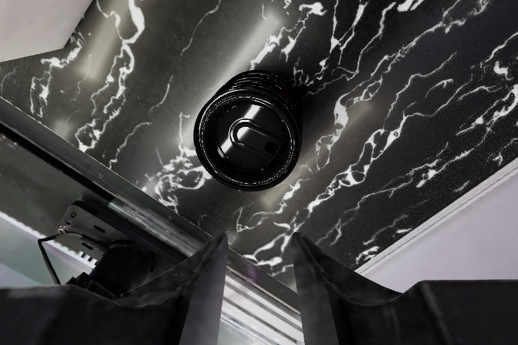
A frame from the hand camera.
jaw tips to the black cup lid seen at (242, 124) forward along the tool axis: 131 millimetres
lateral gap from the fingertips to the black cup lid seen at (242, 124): 15 millimetres to the left
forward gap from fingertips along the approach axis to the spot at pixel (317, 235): 140 millimetres
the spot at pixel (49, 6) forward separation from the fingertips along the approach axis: 177 millimetres
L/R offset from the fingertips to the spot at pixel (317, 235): 74 millimetres to the right
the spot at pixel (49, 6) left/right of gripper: left
